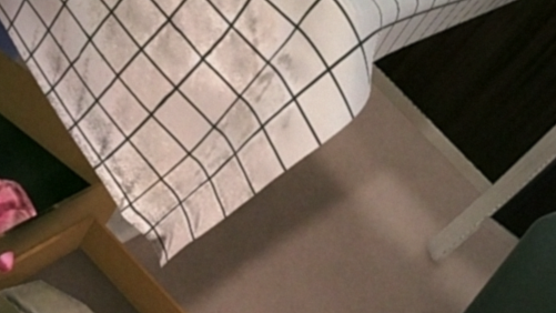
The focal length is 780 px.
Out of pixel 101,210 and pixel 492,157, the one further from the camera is pixel 492,157.
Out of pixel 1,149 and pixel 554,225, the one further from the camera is pixel 554,225.
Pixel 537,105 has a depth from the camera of 150 centimetres.
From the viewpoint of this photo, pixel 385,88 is 167 centimetres away.
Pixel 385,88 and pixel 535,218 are 39 centimetres apart.
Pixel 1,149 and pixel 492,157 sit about 100 centimetres from each other.
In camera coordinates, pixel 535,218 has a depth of 156 centimetres.
